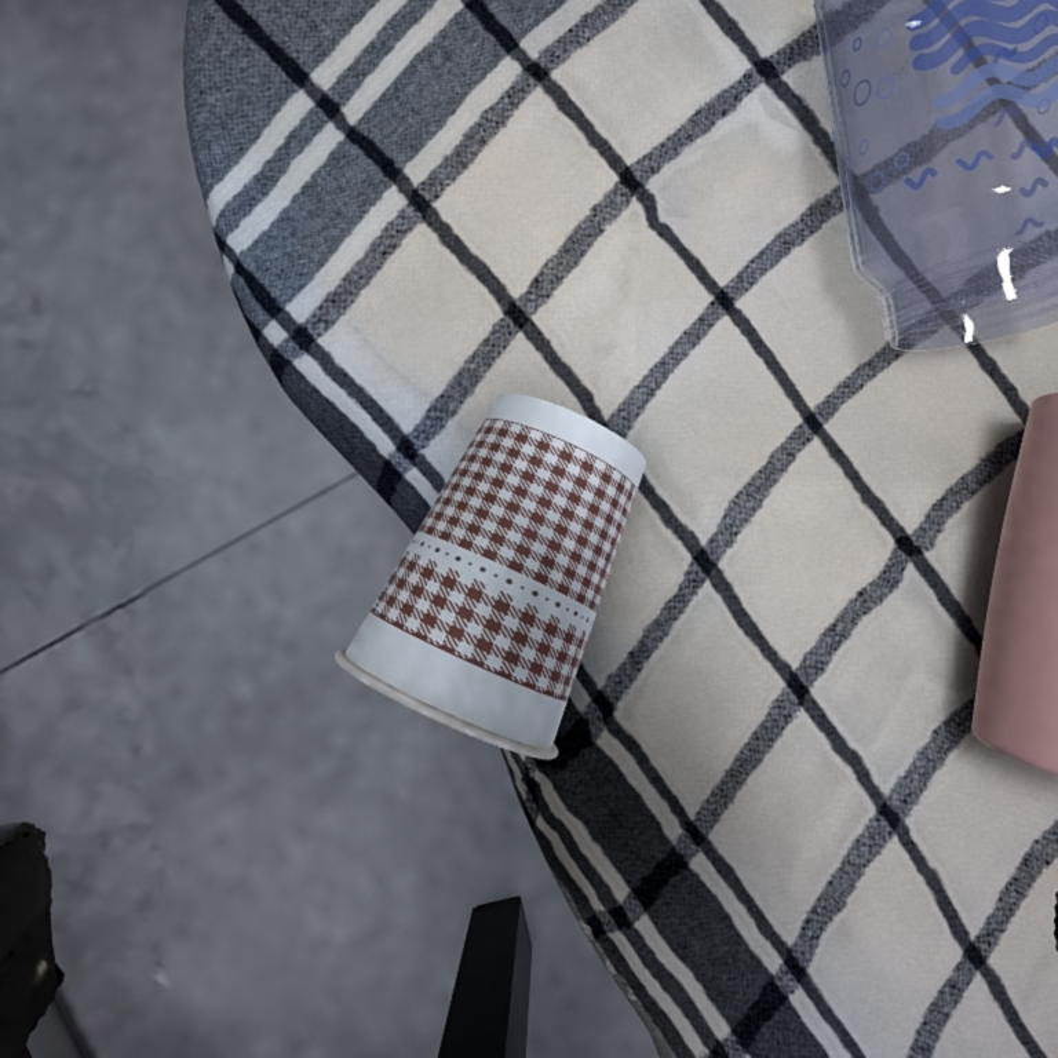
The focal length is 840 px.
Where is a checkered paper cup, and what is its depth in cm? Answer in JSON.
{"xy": [502, 543], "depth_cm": 23.3}
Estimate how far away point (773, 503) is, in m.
0.289
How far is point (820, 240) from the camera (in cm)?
29.3
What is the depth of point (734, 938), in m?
0.282
